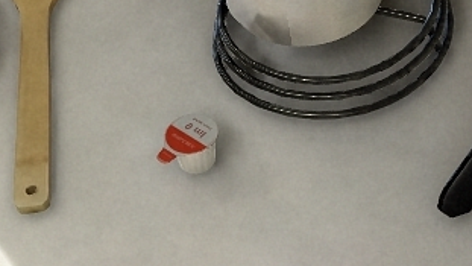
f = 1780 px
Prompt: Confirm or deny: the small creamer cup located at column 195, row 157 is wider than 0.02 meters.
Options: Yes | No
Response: Yes

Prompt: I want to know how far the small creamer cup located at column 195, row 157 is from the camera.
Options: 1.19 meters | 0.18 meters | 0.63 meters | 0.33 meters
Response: 1.19 meters

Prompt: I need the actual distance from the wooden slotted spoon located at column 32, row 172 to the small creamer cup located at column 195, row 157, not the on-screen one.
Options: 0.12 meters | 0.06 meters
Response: 0.12 meters

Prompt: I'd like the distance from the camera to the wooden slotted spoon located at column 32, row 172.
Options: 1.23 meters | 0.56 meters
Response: 1.23 meters

